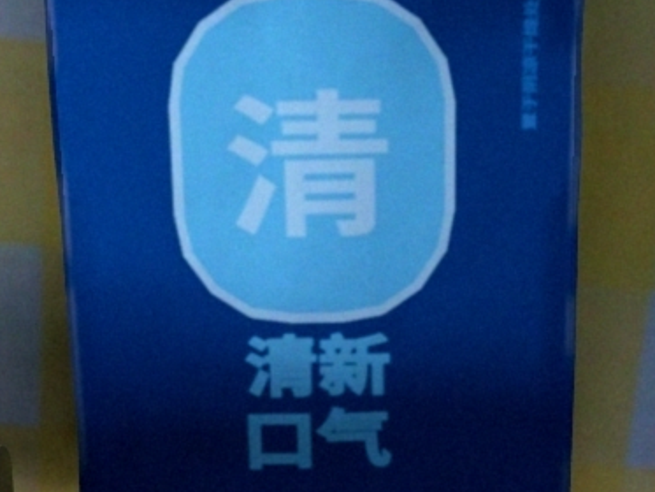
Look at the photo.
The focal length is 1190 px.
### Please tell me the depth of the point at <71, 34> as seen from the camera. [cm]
11.5

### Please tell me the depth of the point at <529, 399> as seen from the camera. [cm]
12.4

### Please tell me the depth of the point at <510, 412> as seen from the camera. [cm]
12.4

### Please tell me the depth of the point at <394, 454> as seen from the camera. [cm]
12.5

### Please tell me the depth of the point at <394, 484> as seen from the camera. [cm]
12.6

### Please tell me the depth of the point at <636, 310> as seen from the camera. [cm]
16.5

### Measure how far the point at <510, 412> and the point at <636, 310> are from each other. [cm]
4.8

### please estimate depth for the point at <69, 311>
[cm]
12.3

